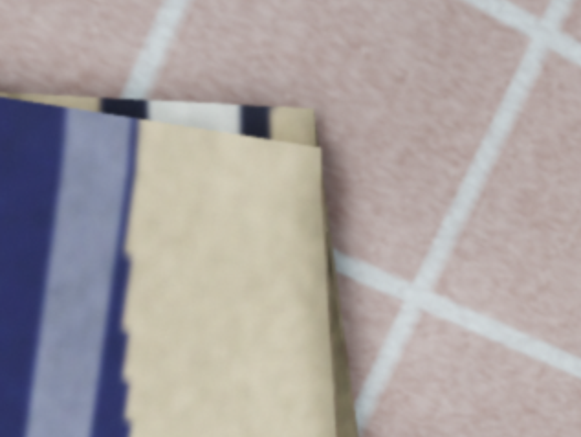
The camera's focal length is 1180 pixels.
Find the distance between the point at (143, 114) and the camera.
142 mm.
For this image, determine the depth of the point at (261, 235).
143 mm, roughly.
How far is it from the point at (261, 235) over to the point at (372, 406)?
~35 mm
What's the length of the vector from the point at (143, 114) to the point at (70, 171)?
~13 mm
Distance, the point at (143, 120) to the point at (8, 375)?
The distance is about 34 mm.
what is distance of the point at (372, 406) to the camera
164 mm from the camera.
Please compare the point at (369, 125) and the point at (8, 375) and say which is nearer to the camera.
The point at (8, 375) is closest.
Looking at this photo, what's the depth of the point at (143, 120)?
It's roughly 139 mm from the lens.
